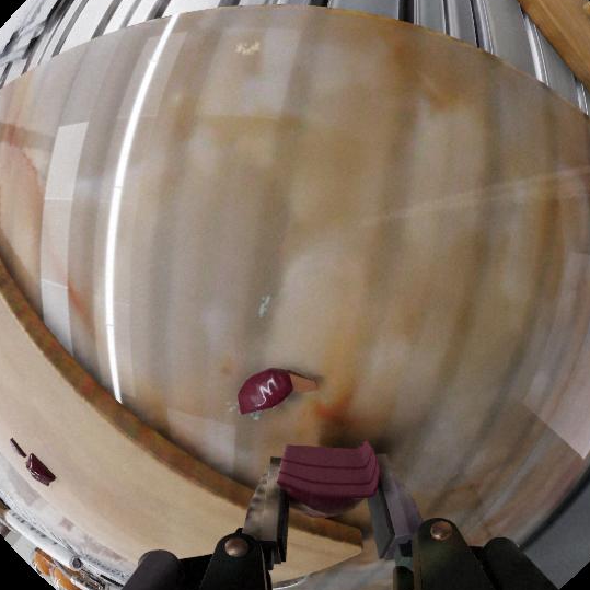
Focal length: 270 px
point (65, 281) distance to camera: 9.9 centimetres.
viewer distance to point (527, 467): 11.6 centimetres.
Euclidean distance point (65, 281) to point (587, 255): 26.5 centimetres.
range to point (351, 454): 8.7 centimetres.
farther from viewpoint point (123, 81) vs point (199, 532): Point (199, 532).
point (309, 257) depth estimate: 9.2 centimetres.
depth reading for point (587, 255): 8.4 centimetres.
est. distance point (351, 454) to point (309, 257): 7.3 centimetres.
